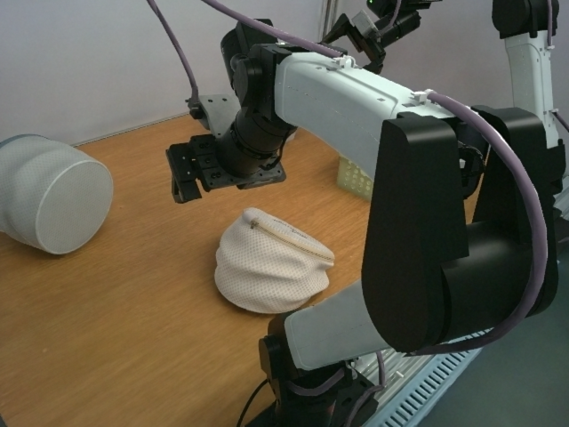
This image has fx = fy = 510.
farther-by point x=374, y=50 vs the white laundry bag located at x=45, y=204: 34.0 centimetres
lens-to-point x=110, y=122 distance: 114.4 centimetres
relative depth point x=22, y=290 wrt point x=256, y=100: 27.3 centimetres
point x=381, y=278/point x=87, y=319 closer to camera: Point x=381, y=278
